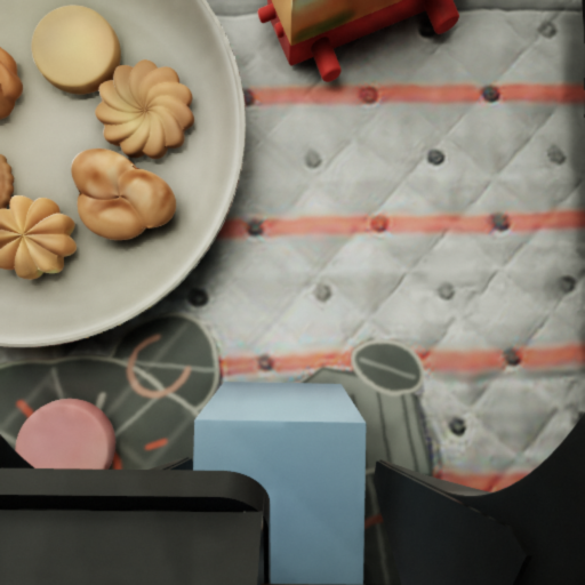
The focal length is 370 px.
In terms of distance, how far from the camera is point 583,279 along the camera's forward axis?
190mm

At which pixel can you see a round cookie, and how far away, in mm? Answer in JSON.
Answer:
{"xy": [75, 51], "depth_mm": 179}

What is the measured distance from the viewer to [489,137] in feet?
0.632

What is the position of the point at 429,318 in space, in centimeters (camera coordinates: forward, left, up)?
(18.9, -6.9, -1.3)

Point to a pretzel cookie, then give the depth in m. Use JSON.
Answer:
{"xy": [119, 199], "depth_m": 0.175}

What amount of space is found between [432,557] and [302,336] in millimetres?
107

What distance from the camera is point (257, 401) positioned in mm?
151

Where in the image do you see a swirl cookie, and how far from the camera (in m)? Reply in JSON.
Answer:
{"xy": [137, 123], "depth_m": 0.178}

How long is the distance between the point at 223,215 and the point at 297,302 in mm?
57

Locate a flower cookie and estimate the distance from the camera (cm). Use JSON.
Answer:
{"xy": [43, 242], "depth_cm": 17.1}

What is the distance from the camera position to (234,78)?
0.169m

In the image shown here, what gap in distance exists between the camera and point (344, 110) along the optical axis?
19.2cm

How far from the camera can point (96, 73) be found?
7.03 inches

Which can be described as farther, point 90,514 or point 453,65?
point 453,65

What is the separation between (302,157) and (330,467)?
14.5 cm

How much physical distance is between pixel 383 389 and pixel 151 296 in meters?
0.122

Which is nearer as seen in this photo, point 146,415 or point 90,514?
point 90,514

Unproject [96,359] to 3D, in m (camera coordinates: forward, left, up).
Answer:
(0.186, 0.098, -0.034)

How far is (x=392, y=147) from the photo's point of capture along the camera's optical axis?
7.49 inches

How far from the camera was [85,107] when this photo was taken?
18.6cm

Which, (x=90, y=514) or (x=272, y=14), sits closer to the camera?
(x=90, y=514)
